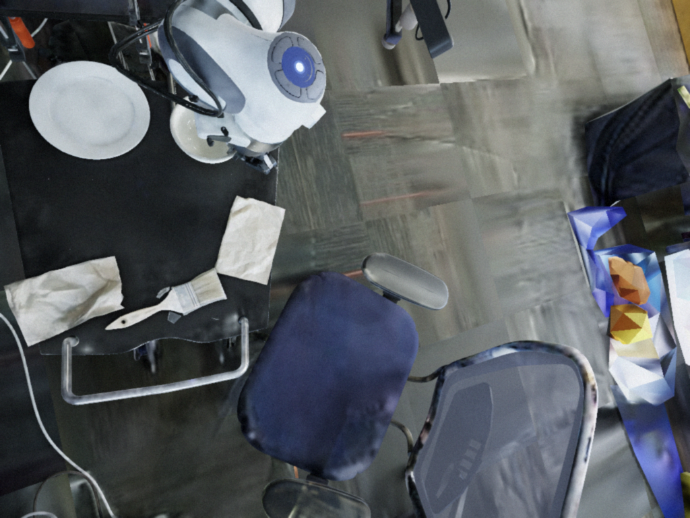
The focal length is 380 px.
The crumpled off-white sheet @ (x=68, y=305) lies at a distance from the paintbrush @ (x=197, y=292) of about twenty-one centimetres.
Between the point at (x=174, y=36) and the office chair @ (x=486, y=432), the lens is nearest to the point at (x=174, y=36).
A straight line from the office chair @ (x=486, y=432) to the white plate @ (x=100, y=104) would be one hundred nine centimetres long.
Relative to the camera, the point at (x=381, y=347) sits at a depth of one hundred eleven centimetres.
